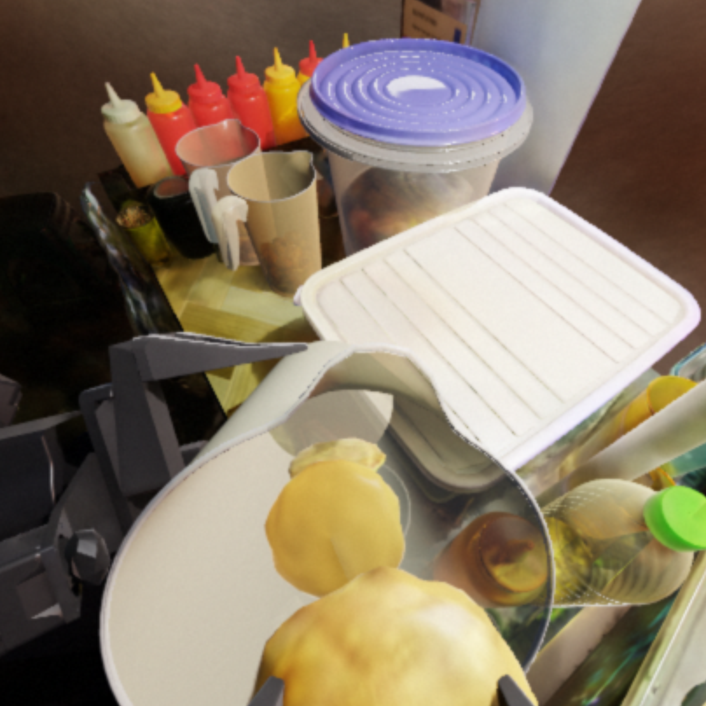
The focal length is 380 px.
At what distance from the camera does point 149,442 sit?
183mm

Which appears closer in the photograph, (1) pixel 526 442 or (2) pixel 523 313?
(1) pixel 526 442

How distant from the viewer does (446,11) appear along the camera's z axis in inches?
21.50

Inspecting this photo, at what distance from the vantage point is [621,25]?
0.382m

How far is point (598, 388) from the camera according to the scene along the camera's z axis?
1.110 ft

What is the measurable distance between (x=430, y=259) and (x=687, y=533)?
0.350m

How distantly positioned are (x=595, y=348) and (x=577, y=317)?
4.1cm

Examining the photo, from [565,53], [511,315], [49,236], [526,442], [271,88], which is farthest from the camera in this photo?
[49,236]

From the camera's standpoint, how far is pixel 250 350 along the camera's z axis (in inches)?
7.84

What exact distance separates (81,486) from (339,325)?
0.270m

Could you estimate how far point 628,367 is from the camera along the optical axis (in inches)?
13.74

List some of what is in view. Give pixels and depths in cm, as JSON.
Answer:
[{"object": "round snack", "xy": [397, 684], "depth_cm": 6.9}, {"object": "jug", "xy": [283, 236], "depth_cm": 50.8}, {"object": "cream squeeze bottle", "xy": [123, 137], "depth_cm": 57.1}]

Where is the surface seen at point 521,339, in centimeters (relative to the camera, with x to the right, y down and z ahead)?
(17.7, -1.3, 38.1)

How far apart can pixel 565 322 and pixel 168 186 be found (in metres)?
0.576

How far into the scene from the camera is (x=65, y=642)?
3.025 feet

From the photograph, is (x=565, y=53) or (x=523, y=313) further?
(x=565, y=53)

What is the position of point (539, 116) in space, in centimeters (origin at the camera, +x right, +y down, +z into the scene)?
(24.8, -30.9, 49.4)

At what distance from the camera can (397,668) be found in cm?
7.0
